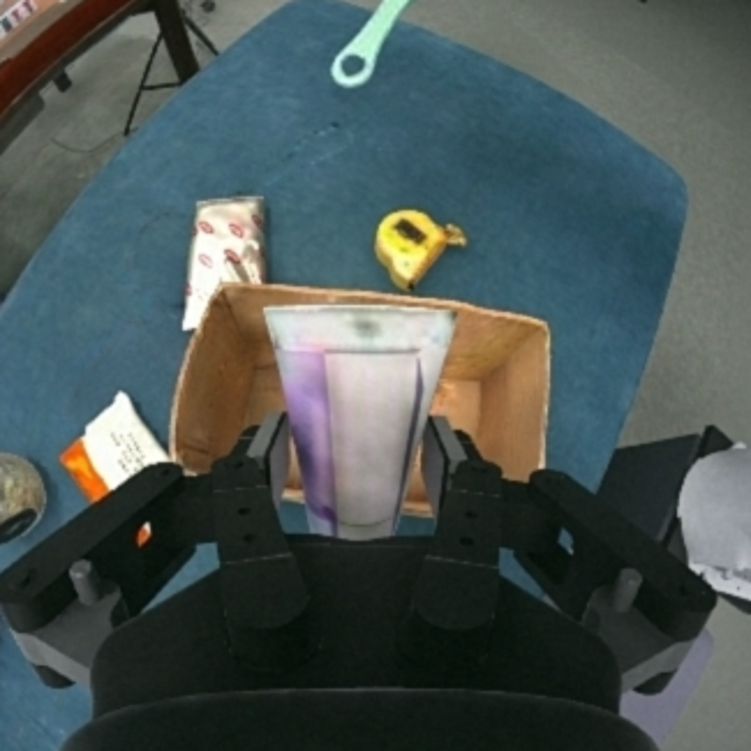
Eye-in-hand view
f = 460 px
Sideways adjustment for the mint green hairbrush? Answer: Right 14mm.
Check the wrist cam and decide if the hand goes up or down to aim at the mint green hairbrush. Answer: Up.
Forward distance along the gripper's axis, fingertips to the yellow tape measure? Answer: 328mm.
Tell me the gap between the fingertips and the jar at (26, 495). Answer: 393mm.
